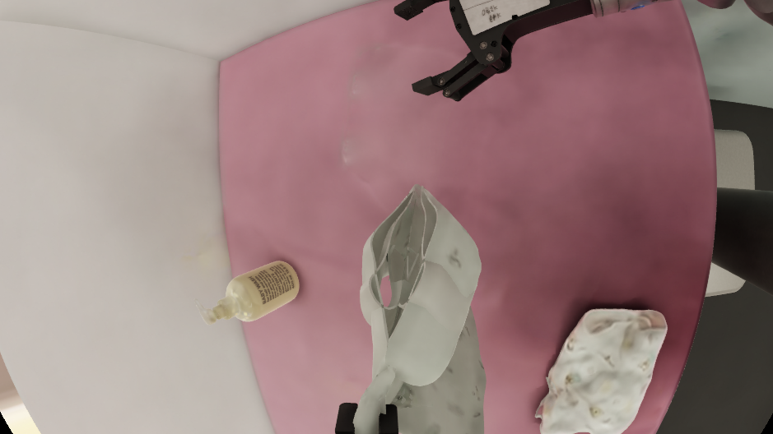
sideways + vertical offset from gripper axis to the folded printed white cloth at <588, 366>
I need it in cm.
25.8 centimetres right, 12.0 centimetres down.

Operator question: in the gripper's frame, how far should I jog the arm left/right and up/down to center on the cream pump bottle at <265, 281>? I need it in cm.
17.0 centimetres left, 4.6 centimetres down.

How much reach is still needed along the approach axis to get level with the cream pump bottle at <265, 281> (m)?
0.294 metres.

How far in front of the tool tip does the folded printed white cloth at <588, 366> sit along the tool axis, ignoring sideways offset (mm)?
155 millimetres.

